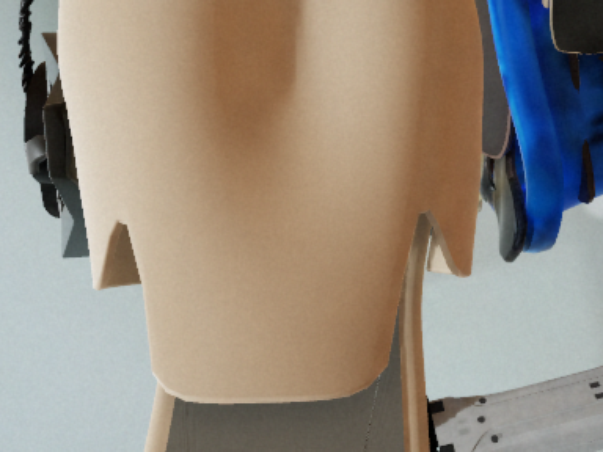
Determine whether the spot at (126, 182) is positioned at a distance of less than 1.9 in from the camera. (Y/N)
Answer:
N
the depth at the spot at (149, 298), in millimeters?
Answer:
Roughly 93 mm from the viewpoint.
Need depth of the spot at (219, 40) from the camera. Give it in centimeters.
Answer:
11.4 cm or so.
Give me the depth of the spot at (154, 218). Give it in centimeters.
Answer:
The depth is 9.9 cm.
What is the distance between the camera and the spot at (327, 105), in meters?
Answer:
Maybe 0.109 m.
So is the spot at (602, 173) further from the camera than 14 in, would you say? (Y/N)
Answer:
Y
